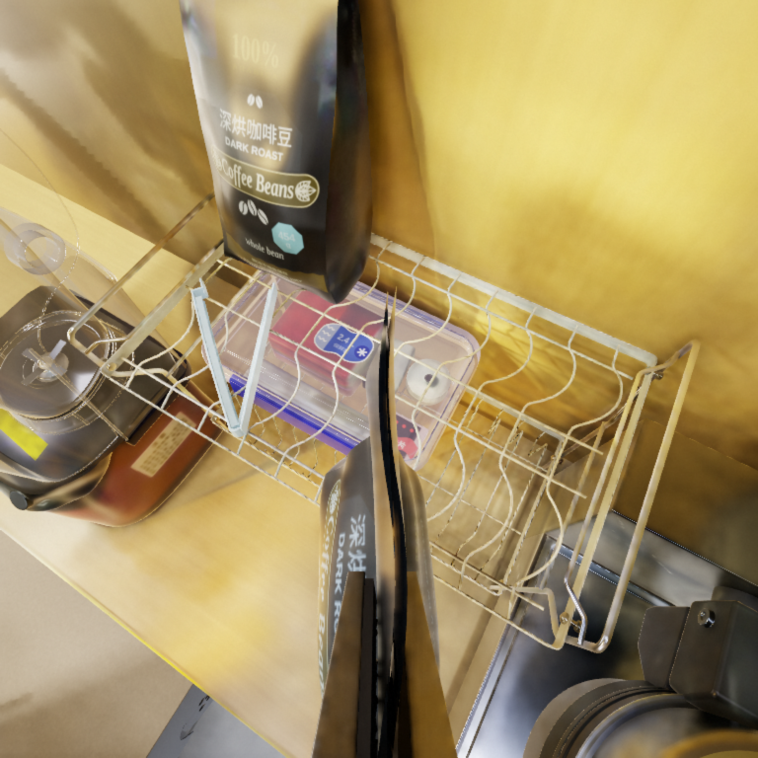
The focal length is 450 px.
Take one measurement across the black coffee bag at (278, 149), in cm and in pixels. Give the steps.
True size ≈ 12.1 cm
Opposite edges: (208, 156), (370, 142)
Apparent size = √((370 - 208)² + (156 - 142)²) = 163 px
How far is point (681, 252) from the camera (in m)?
0.28
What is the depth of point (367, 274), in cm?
50.0
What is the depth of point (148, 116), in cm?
47.4
